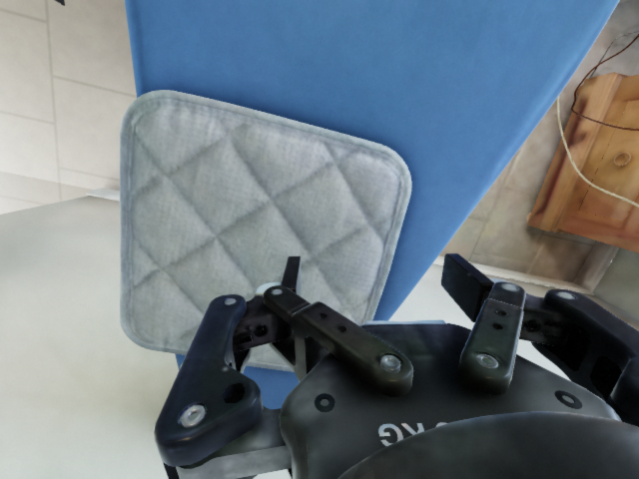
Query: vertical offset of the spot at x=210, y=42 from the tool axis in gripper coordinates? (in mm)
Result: Move 133 millimetres up.
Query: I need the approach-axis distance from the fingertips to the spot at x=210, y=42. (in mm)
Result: That'd be 52 millimetres.
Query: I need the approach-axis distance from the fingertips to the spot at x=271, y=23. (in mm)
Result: That'd be 53 millimetres.
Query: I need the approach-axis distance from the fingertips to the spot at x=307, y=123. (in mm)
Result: That'd be 50 millimetres.
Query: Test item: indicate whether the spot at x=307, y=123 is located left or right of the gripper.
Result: Going by the photo, left.
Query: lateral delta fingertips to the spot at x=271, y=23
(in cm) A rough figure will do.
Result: Just about 6 centimetres to the left.
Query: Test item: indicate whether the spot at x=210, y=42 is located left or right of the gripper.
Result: That's left.
